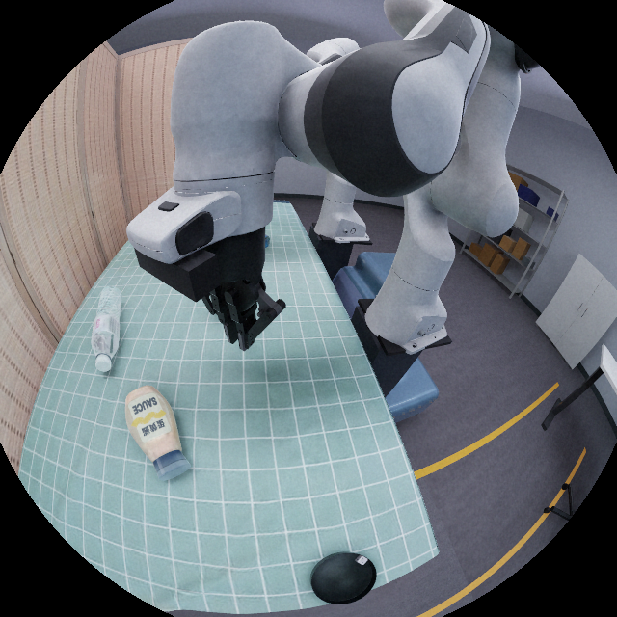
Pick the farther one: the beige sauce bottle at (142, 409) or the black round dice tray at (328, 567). beige sauce bottle
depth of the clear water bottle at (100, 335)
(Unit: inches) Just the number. 11.8
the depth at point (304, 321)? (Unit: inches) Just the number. 19.2
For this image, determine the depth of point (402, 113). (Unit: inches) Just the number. 2.8
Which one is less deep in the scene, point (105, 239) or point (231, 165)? point (231, 165)
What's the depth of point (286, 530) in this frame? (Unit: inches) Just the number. 7.7
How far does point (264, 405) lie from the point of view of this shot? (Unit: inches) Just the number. 13.2
